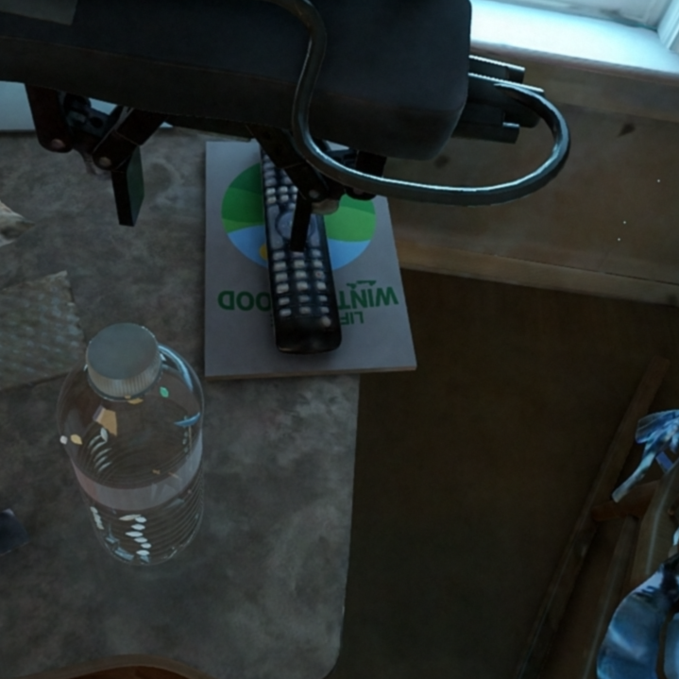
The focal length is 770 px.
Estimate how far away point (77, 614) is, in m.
0.431
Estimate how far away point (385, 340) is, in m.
0.572
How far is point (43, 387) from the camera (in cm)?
50.9
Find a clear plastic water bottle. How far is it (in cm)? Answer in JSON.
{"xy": [142, 504], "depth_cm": 36.9}
